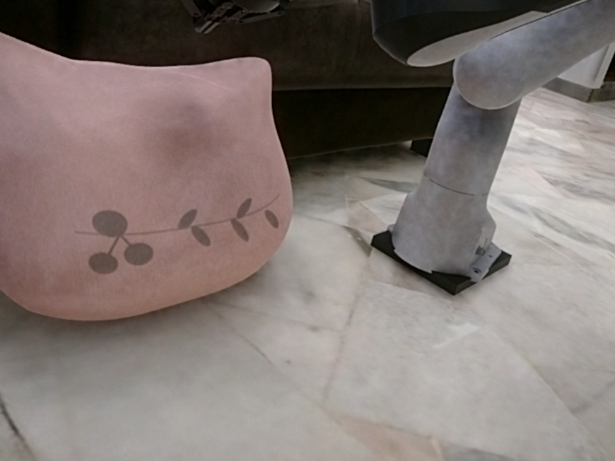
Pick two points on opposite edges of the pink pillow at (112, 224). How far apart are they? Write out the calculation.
Actual size ≈ 29.4 cm
Endpoints: (102, 320), (131, 65)
Size in the image = √((131 − 102)² + (320 − 65)²) = 257 px
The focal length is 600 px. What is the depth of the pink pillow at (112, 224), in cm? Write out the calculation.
Depth = focal length × actual size ÷ size in the image = 600 × 29.4 ÷ 257 = 68.6 cm
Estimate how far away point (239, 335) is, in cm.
74.2
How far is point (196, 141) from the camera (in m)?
0.71
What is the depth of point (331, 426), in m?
0.64
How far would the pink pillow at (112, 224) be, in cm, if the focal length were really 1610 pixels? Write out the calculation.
Depth = focal length × actual size ÷ size in the image = 1610 × 29.4 ÷ 257 = 184.2 cm
